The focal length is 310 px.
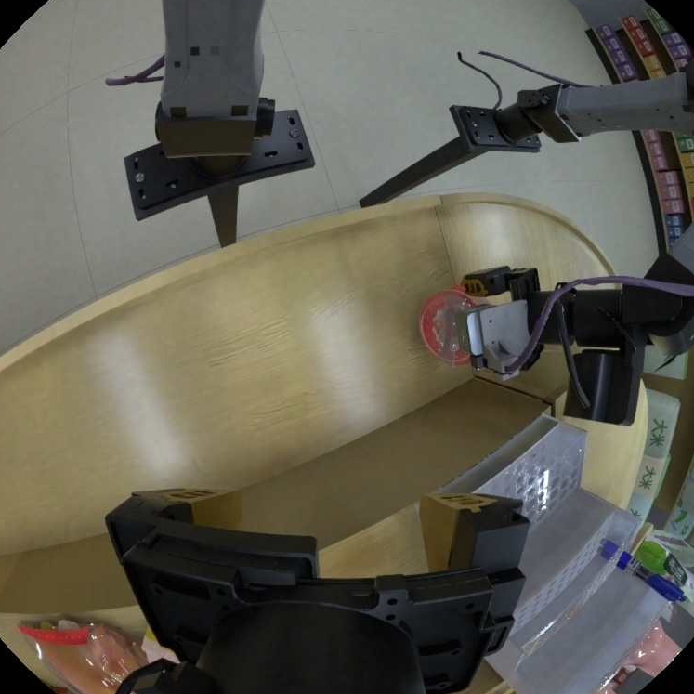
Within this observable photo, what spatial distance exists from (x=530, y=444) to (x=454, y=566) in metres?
0.230

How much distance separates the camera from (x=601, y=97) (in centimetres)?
20.0

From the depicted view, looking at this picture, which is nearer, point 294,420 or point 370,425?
point 294,420

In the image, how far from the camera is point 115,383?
0.277m

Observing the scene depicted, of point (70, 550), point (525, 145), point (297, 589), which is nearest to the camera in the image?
point (297, 589)

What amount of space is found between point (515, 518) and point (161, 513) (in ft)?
0.385

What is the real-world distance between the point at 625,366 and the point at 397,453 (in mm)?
251

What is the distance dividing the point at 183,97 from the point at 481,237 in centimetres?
41.2

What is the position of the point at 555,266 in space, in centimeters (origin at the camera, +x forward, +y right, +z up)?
(48.5, 39.1, 15.1)

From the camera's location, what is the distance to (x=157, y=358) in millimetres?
292

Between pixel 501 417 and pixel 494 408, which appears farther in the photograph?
pixel 494 408

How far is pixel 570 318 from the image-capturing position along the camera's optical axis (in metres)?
0.246

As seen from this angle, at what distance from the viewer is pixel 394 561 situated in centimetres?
26.2

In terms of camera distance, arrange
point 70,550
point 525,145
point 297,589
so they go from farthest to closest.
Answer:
1. point 525,145
2. point 70,550
3. point 297,589

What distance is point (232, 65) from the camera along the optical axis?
0.108 metres

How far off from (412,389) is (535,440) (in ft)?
0.581

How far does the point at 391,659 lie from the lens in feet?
0.138

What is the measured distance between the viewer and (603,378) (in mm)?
203

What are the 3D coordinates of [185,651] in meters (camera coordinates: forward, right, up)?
(0.058, -0.053, -0.101)

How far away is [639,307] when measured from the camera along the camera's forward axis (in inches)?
6.64

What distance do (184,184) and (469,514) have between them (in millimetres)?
353

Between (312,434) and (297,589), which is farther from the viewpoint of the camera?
(312,434)

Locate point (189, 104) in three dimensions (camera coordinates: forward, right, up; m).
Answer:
(0.129, -0.093, 0.142)
